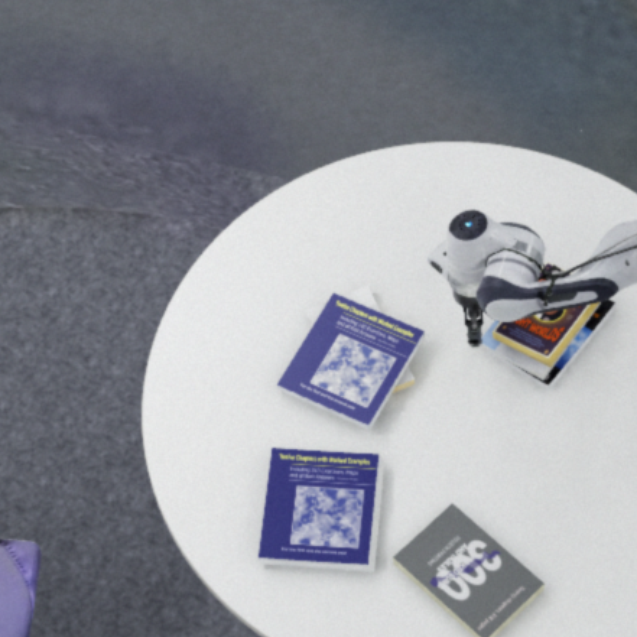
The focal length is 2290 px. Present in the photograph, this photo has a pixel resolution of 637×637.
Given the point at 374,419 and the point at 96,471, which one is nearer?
the point at 374,419

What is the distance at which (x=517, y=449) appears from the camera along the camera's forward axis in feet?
14.224

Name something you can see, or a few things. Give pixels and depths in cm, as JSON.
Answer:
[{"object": "dark blue book", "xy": [302, 500], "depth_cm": 426.1}]

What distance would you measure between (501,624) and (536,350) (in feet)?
1.814

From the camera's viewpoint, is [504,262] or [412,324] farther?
[412,324]

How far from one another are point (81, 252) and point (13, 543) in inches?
46.32

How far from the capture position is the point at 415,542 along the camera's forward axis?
4214 millimetres

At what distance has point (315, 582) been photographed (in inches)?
165.95

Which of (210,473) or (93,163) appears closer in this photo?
(210,473)

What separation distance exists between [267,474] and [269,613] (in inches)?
11.13

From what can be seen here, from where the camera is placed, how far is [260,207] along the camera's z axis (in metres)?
4.646

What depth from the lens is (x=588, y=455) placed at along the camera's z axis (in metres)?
4.322

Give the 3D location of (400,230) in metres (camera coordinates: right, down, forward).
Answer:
(0.165, -0.177, 4.601)

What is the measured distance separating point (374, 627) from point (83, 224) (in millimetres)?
1723

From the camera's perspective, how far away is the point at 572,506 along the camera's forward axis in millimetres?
4270

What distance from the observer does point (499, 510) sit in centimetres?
427.2

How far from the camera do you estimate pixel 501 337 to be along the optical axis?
173.18 inches

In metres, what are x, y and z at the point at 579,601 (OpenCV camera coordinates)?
(0.475, 0.514, 4.171)
